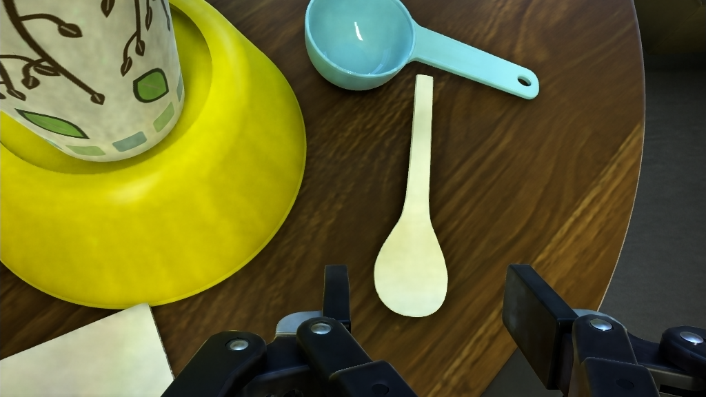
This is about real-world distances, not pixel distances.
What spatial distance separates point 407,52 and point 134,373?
0.695 feet

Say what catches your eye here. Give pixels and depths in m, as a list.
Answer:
- light blue measuring scoop [356, 56]: 0.303 m
- beige spoon [422, 278]: 0.258 m

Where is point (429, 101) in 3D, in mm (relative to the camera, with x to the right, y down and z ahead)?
(45, -56, 294)

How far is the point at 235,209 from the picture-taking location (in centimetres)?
23.2

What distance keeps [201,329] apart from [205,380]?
153 millimetres

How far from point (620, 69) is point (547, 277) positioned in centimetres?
15.1

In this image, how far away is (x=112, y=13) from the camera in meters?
0.131

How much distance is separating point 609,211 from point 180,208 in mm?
229

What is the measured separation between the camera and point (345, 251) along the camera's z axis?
0.862 ft

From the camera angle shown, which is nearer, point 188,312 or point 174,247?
point 174,247

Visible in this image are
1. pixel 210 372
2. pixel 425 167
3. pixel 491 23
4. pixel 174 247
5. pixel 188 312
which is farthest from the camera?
pixel 491 23

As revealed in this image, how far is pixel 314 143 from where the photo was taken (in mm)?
283

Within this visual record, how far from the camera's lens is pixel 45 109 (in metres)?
0.153

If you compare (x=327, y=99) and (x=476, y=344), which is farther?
(x=327, y=99)

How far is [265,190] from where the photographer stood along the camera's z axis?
24.5 cm

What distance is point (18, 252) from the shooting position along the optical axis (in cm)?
22.5

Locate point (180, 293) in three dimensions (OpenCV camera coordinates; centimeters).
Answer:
(-8.3, 4.5, 24.3)

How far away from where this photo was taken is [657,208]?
103.0cm
